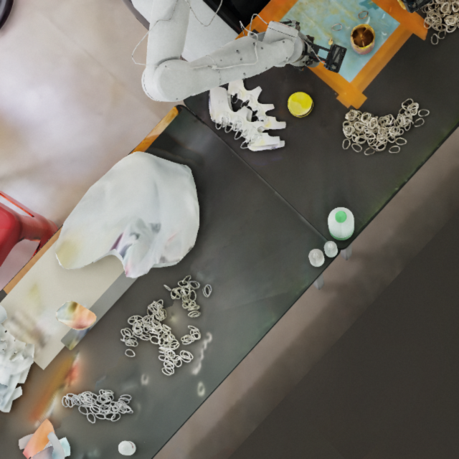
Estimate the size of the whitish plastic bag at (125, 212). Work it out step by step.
Real span ≈ 33.3 cm
Edges: (75, 206), (199, 223)
Apparent span = sqrt((199 - 75)^2 + (223 - 206)^2) = 125 px
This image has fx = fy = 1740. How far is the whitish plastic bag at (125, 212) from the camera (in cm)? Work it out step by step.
Depth = focal length * real span / apparent span = 1740 * 33.3 / 125 = 463.5 cm
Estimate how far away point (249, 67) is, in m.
4.285
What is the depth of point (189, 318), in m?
4.610
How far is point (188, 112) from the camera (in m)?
4.685
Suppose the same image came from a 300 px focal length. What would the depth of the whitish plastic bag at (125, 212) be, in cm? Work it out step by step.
Depth = focal length * real span / apparent span = 300 * 33.3 / 125 = 79.9 cm
